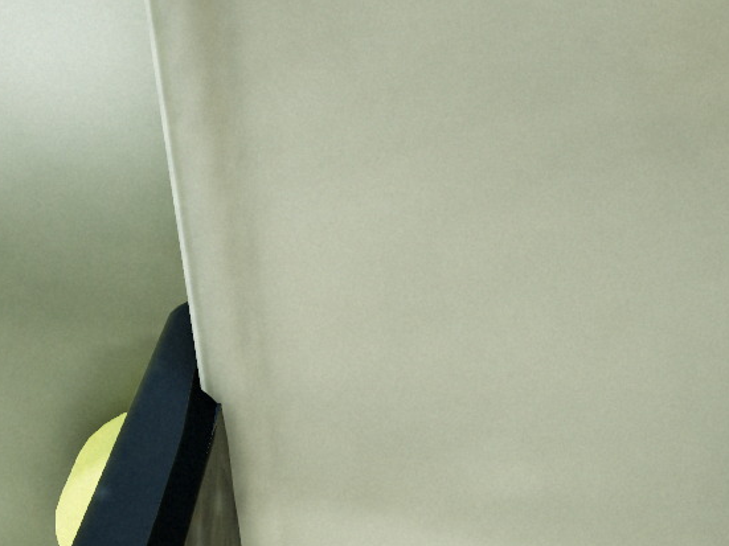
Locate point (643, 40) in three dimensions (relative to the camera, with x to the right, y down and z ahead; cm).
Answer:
(1.5, -1.3, 4.9)

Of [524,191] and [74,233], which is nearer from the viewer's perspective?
[524,191]

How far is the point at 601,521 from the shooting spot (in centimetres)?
6.7

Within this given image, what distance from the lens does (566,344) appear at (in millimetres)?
59

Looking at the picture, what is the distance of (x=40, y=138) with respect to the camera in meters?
0.111

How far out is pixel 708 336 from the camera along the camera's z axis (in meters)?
0.058

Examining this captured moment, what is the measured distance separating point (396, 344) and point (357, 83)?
0.018 meters

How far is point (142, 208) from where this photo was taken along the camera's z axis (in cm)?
11.5

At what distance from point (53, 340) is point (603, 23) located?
0.098 metres

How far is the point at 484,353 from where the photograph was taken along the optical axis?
0.060 meters

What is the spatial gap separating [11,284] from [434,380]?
0.261ft

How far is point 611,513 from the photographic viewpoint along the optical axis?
67 millimetres

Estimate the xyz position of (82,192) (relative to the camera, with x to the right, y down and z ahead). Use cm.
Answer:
(-3.5, -1.0, 11.4)

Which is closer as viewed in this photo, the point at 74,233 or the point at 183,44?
the point at 183,44

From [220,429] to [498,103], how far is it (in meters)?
0.028

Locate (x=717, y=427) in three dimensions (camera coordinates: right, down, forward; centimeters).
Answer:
(2.4, 1.1, 6.2)

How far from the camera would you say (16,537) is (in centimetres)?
14.7

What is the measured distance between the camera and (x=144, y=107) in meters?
0.108

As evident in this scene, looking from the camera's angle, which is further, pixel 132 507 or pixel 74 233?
pixel 74 233

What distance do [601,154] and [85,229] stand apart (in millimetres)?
81

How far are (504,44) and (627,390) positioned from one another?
0.026 m
